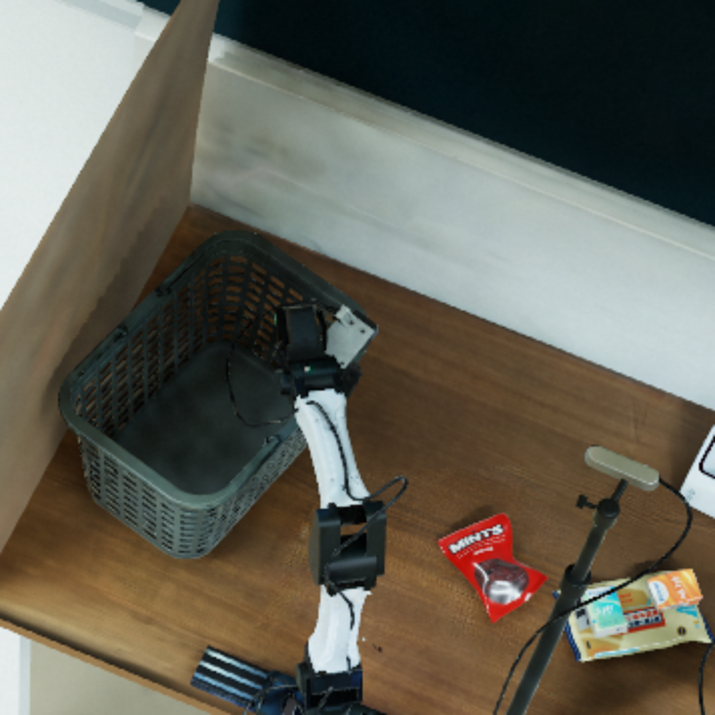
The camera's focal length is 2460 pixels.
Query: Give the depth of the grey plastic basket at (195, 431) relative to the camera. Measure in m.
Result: I'd say 3.76 m.
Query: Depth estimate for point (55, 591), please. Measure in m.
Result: 3.62 m or so.
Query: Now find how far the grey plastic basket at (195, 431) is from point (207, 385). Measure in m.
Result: It's about 0.09 m.
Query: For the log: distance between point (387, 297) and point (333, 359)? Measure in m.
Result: The distance is about 0.67 m.
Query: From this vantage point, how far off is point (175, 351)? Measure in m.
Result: Around 3.75 m.
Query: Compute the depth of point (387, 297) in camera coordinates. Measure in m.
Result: Roughly 3.97 m.
